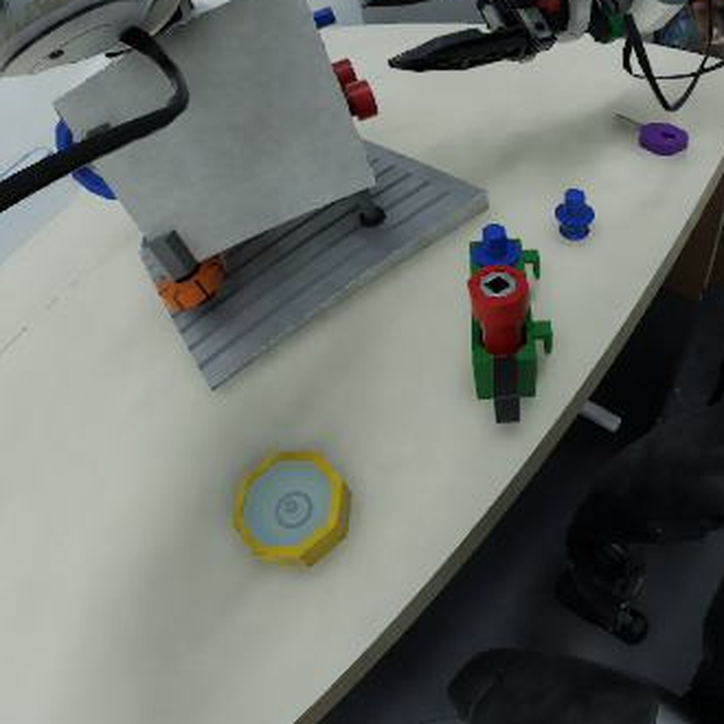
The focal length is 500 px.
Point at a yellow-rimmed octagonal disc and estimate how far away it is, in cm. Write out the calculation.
Pixel: (288, 501)
Opposite edges: (248, 545), (335, 474)
Size in pixels = sqrt((335 - 248)^2 + (545 - 474)^2) = 112 px
True size: about 4.5 cm
Distance = focal length * true size / size in pixels = 500 * 4.5 / 112 = 20.1 cm
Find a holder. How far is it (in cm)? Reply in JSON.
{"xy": [510, 374], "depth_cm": 18.7}
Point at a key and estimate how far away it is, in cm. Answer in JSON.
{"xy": [668, 141], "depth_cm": 29.8}
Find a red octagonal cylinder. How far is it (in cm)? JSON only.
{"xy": [492, 301], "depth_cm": 17.5}
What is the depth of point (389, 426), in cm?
22.2
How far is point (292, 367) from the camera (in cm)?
25.7
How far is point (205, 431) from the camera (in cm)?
24.5
